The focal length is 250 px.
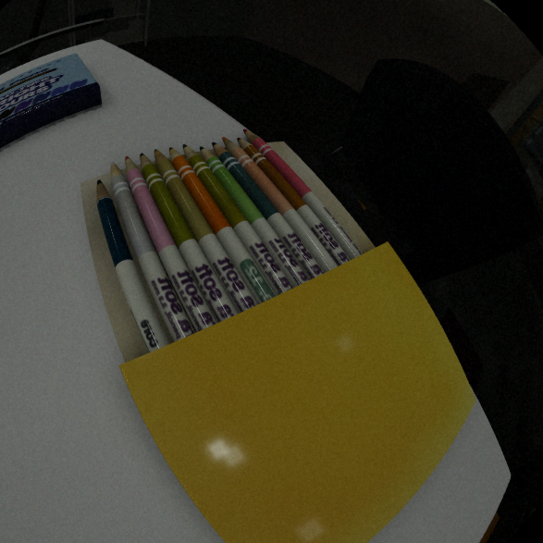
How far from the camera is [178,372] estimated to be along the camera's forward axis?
0.06m

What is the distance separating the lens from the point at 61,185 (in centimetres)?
8.8

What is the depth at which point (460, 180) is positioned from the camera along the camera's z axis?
0.35m

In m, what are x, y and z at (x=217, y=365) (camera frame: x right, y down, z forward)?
(-0.014, 0.026, 0.065)

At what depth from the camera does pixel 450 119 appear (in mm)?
343

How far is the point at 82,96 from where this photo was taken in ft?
0.36

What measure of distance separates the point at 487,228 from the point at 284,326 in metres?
0.42

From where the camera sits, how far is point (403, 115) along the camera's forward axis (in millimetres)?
428

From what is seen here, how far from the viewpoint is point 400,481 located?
0.200ft

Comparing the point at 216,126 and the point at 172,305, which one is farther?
the point at 216,126

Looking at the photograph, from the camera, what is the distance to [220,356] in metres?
0.07

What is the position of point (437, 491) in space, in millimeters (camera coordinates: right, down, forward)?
(82, 102, 69)

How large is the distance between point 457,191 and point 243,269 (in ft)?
1.53

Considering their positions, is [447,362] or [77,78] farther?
[77,78]

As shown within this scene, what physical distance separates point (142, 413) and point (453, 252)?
0.47m

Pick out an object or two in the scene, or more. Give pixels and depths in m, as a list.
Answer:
- blue pencil [113,234]: 0.076 m
- pink pencil [153,221]: 0.083 m
- light grey pencil [172,319]: 0.070 m
- blue marker box [69,77]: 0.112 m
- black chair [448,152]: 0.365 m
- olive pencil [215,294]: 0.077 m

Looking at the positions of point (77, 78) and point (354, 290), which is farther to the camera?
point (77, 78)

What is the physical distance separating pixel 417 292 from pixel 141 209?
0.402ft
